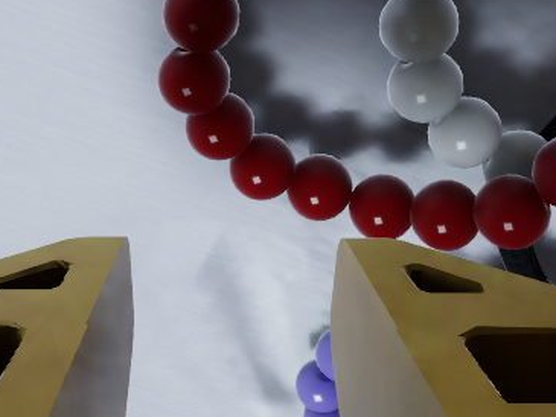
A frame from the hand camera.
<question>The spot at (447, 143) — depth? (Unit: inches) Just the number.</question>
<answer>4.7</answer>
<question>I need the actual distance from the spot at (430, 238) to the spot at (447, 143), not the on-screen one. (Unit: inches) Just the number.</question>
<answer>0.5</answer>
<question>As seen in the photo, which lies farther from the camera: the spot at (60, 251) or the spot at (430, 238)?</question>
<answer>spot at (430, 238)</answer>
